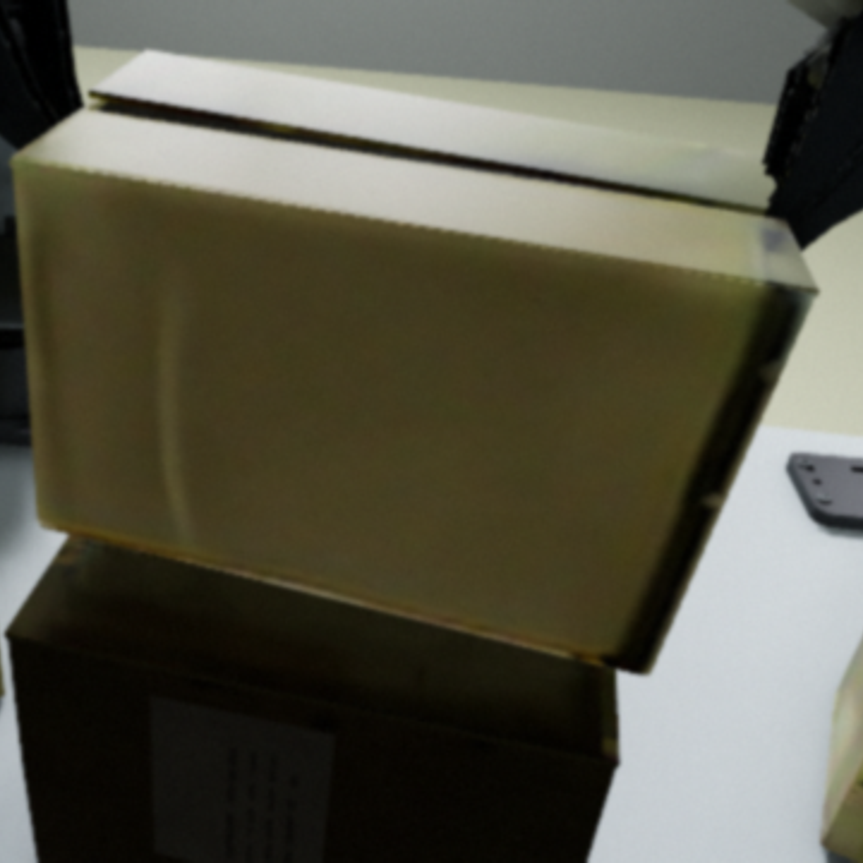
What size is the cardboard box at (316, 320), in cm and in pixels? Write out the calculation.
True size ≈ 20.5 cm
Opposite edges: (19, 247), (757, 428)
Size in pixels = √((757 - 19)² + (428 - 247)²) = 760 px
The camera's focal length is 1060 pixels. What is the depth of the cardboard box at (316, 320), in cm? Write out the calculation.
Depth = focal length · true size / size in pixels = 1060 · 20.5 / 760 = 28.6 cm
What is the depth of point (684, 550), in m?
0.298
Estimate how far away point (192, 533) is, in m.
0.340
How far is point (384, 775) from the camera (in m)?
0.350
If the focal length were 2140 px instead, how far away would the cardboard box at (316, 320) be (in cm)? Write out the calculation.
Depth = focal length · true size / size in pixels = 2140 · 20.5 / 760 = 57.7 cm
